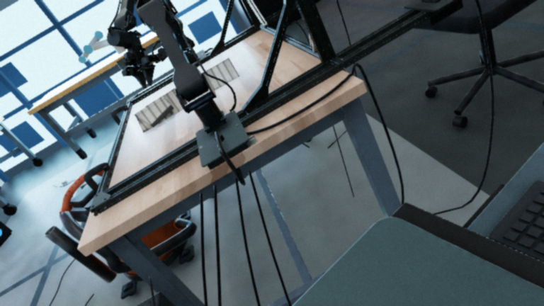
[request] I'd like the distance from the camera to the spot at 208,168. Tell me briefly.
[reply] Around 84.9 cm.
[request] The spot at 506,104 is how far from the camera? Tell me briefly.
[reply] Somewhere near 166.8 cm.
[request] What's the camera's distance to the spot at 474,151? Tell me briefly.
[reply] The spot at 474,151 sits about 153.0 cm away.
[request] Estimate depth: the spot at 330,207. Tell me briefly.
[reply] Around 167.2 cm.
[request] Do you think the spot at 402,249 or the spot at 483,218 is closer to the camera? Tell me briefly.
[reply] Looks like the spot at 402,249.
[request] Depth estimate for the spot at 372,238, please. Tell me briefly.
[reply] Depth: 51.3 cm.
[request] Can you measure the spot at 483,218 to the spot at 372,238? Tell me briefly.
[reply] It's about 23.1 cm.
